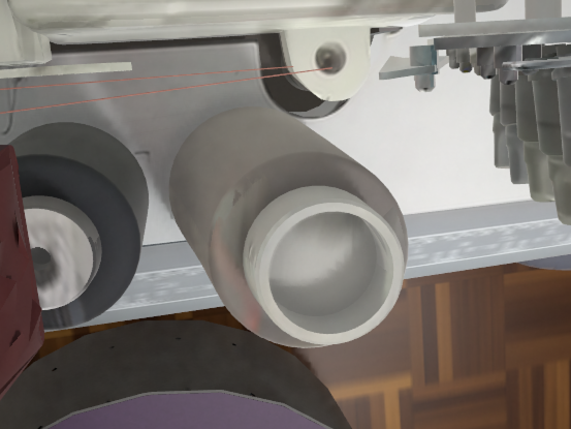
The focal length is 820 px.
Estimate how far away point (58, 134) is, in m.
0.30
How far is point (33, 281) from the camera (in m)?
0.08
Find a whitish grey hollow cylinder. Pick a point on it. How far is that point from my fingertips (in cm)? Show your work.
Where the fingertips would meet: pixel (380, 253), depth ≈ 8.0 cm
Whitish grey hollow cylinder: pixel (233, 183), depth ≈ 24.5 cm
Forward = object depth - fingertip depth = 24.5 - 8.0 = 16.5 cm
Right of the fingertips ≈ -4.4 cm
Down from the fingertips ≈ -2.0 cm
Total distance = √(forward² + right² + down²) = √(16.5² + (-4.4)² + (-2.0)²) = 17.2 cm
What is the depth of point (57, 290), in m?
0.25
